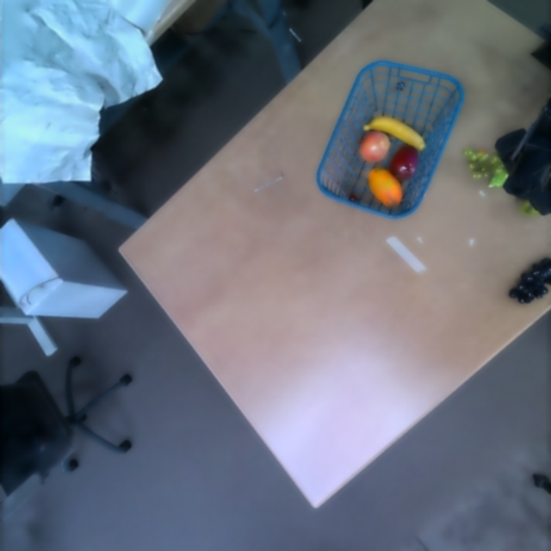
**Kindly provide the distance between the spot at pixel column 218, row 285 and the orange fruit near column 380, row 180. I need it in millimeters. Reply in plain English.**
Looks like 520 millimetres.

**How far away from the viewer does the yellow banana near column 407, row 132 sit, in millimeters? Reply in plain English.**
Its depth is about 1031 millimetres.

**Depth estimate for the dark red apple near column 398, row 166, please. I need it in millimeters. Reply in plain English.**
That's 997 millimetres.

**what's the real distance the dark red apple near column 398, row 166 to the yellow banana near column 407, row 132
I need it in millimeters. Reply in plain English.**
Estimated: 108 millimetres.

